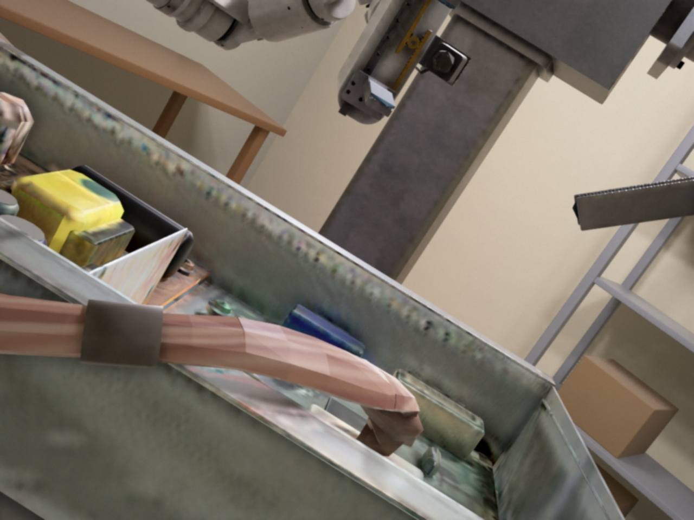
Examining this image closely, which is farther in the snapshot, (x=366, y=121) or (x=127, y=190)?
(x=366, y=121)

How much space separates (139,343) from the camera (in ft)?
0.32

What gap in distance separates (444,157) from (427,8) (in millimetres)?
370

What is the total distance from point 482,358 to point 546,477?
5.0 cm

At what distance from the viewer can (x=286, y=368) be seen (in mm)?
109

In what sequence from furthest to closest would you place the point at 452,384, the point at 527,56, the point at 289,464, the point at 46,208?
the point at 527,56, the point at 452,384, the point at 46,208, the point at 289,464

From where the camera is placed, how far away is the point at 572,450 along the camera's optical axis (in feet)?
0.64

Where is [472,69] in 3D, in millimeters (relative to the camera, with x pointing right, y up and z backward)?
(155, 235, -972)

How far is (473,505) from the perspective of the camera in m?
0.21

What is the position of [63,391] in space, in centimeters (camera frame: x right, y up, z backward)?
(-4.4, -2.0, -12.1)

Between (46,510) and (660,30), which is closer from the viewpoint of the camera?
(46,510)

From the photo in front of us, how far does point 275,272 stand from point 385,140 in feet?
2.57

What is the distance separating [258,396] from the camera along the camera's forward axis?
112 millimetres

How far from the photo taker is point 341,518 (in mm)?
118

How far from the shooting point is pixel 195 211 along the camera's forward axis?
9.65 inches

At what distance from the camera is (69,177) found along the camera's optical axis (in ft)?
0.63

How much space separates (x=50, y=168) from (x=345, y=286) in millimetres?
100
